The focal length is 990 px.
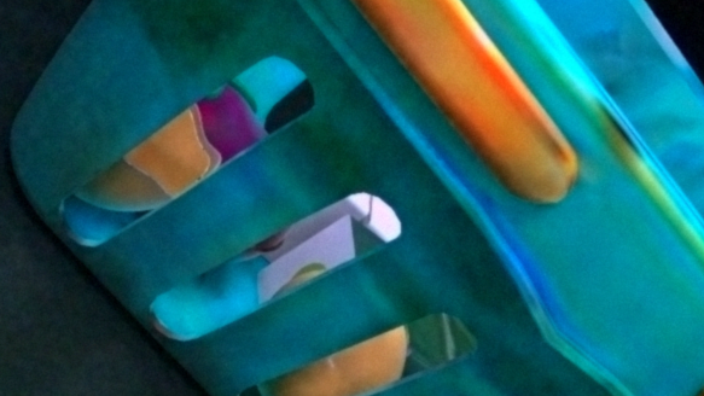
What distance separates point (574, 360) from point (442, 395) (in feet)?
0.142

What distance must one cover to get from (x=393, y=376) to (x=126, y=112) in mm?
100

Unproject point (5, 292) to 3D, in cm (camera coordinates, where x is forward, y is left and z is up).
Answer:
(22.2, 7.9, -2.2)

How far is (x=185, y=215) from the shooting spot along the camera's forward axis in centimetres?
21.5

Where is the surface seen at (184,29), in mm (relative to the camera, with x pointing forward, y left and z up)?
(190, 32, 32)

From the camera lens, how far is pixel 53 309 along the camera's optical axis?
0.231m

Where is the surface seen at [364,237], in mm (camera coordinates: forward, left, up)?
(288, -3, -11)

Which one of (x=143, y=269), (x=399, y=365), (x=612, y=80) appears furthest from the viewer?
(x=612, y=80)

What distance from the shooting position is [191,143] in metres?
0.266

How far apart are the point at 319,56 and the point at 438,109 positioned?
29 millimetres

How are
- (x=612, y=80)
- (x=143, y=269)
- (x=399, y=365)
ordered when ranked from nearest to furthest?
1. (x=143, y=269)
2. (x=399, y=365)
3. (x=612, y=80)

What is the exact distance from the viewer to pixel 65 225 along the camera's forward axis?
23.5cm

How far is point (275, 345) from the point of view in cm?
22.9

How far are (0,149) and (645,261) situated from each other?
159 mm

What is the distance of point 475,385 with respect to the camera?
215 mm

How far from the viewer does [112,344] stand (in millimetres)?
241

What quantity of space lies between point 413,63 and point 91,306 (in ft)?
0.399

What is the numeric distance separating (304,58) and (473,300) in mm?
60

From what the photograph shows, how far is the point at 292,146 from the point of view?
0.194 m

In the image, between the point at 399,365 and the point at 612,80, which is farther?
the point at 612,80

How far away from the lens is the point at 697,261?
0.172m

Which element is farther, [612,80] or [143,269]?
[612,80]
